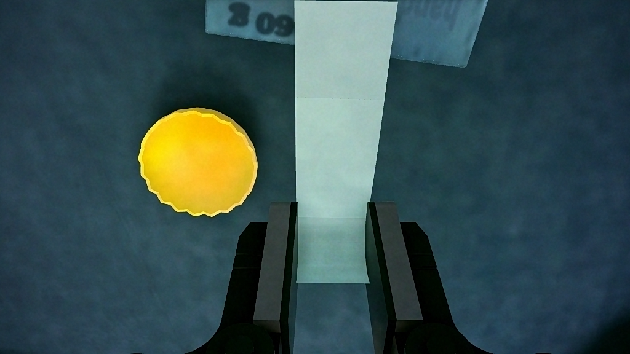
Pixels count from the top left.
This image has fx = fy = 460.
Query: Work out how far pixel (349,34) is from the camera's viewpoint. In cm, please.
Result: 8.7 cm.
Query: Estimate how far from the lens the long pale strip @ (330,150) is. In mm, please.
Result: 105 mm.
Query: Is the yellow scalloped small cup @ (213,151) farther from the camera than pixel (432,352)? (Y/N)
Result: Y.
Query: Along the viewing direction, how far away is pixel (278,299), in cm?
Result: 9.1 cm.
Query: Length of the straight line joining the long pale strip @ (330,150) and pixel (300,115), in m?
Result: 0.011 m.
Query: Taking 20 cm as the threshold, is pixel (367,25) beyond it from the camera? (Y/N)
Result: N.
